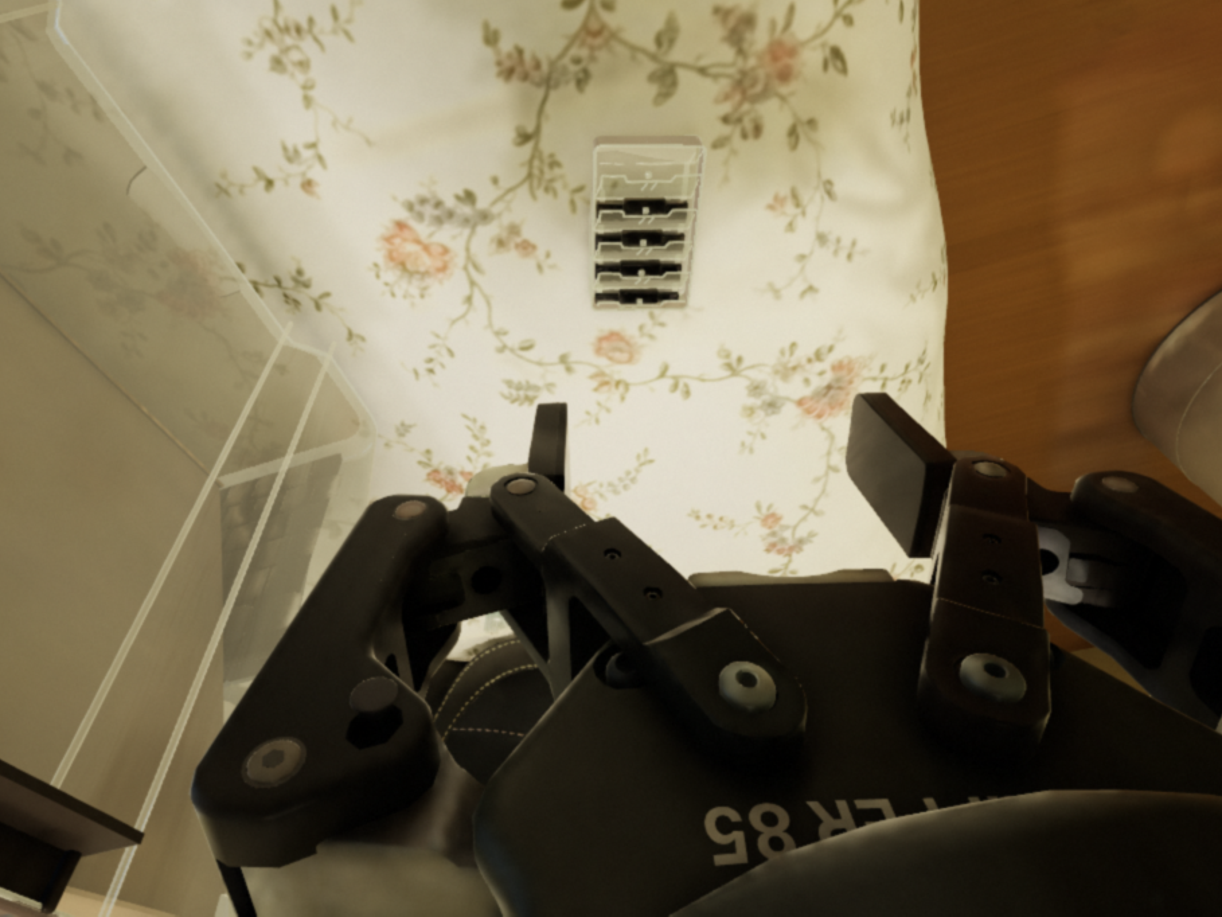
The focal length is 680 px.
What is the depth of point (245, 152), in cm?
28.4
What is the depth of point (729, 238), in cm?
30.9
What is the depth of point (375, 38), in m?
0.255
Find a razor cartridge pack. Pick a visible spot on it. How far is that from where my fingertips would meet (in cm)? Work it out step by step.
Where the fingertips would meet: pixel (703, 424), depth ≈ 17.2 cm
Razor cartridge pack: pixel (649, 242), depth ≈ 29.8 cm
Ahead = object depth - fingertip depth = 29.8 - 17.2 = 12.6 cm
Right of the fingertips ≈ -0.2 cm
Down from the fingertips ≈ -7.5 cm
Straight-line distance = sqrt(ahead^2 + right^2 + down^2) = sqrt(12.6^2 + (-0.2)^2 + (-7.5)^2) = 14.7 cm
